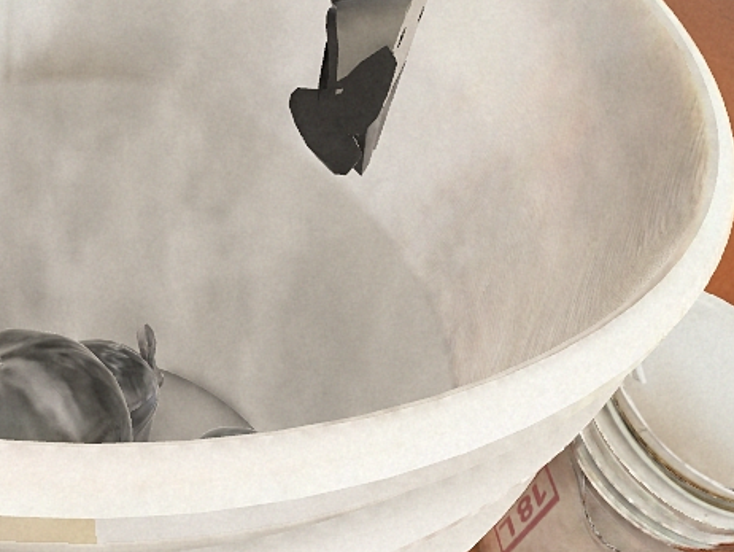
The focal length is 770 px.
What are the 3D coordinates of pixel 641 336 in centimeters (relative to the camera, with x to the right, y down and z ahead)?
(3.8, 0.9, 10.1)

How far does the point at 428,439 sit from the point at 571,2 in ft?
0.671

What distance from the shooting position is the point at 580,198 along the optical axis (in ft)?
0.741

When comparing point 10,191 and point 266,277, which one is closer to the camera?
point 10,191

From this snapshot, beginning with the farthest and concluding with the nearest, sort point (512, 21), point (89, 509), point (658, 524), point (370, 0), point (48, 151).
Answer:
point (658, 524) > point (48, 151) > point (512, 21) > point (370, 0) > point (89, 509)

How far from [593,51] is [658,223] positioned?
0.093 m

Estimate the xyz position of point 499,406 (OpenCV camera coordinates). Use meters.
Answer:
(0.015, 0.015, 0.086)

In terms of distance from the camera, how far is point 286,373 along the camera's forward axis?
45.0 centimetres

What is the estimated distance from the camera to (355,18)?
0.511 feet

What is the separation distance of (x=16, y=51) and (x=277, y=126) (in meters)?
0.133

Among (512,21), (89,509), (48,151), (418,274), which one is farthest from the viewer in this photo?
(48,151)

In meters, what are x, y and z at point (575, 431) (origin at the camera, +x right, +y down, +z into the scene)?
(0.035, 0.027, 0.126)

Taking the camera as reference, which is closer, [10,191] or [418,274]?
[418,274]

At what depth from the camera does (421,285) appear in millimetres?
330

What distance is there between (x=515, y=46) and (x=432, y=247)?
0.093 m

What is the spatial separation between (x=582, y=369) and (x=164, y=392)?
442 millimetres

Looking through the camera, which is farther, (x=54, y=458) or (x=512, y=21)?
(x=512, y=21)

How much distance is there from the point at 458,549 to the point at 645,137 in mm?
119

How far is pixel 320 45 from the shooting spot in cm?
33.3

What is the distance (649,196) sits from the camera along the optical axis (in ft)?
0.589

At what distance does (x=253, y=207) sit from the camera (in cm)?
40.2

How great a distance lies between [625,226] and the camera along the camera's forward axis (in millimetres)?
187

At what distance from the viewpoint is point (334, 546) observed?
100 mm
